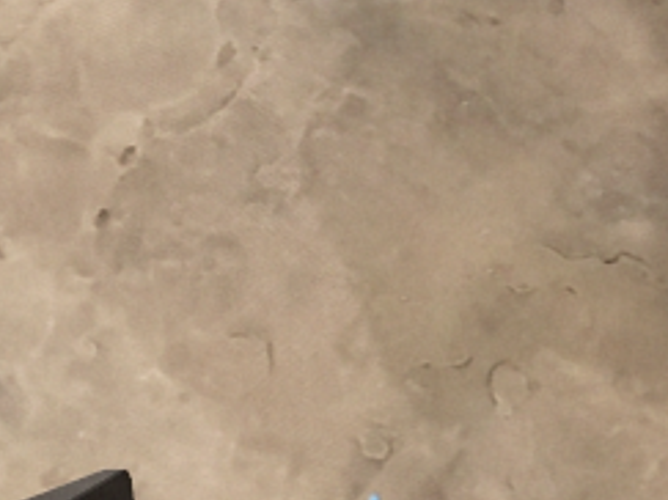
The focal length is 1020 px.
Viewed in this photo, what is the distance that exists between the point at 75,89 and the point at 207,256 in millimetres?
295

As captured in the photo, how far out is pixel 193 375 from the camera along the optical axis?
121.8 cm

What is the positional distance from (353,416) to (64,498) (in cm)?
109.3

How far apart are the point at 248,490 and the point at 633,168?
59.6 cm

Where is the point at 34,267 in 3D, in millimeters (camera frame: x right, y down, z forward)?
(-356, 21, 1287)

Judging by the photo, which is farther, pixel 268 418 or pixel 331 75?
pixel 331 75

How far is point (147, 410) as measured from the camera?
47.70 inches

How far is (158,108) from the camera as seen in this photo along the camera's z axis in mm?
1337

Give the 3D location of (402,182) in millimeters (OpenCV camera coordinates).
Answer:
(85, -84, 1263)

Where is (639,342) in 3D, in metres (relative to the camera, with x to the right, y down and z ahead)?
(0.356, 0.108, 1.161)

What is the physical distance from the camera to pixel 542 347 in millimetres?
1174

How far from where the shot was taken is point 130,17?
54.57 inches

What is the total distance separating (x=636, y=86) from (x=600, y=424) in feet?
1.434

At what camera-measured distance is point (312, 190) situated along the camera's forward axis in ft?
4.181

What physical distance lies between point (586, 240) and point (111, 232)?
579mm

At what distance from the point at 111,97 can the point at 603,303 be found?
2.215ft

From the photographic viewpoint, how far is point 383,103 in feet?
4.269

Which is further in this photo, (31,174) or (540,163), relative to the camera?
(31,174)

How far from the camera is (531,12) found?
51.88 inches

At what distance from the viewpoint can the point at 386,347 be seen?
1.199 m
